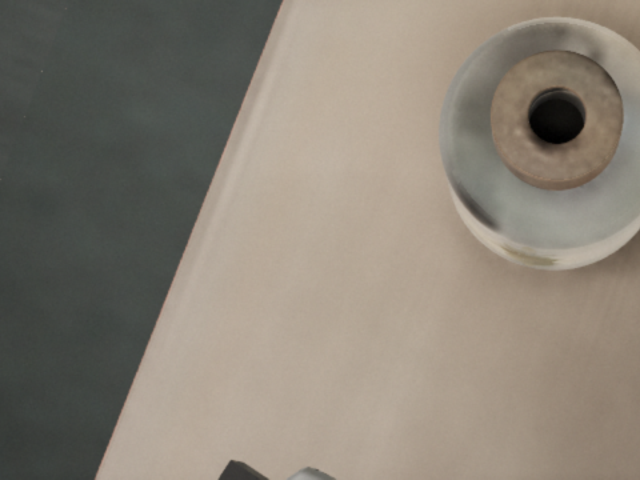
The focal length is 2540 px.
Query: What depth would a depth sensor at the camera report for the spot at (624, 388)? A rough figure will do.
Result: 82 centimetres
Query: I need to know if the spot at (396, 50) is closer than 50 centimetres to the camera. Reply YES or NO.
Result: NO
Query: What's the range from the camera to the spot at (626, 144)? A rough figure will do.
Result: 74 centimetres
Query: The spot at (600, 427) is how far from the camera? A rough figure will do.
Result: 82 centimetres
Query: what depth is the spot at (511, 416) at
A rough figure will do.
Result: 82 centimetres
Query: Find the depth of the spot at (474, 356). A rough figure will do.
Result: 82 centimetres
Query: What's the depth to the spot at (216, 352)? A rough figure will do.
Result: 83 centimetres
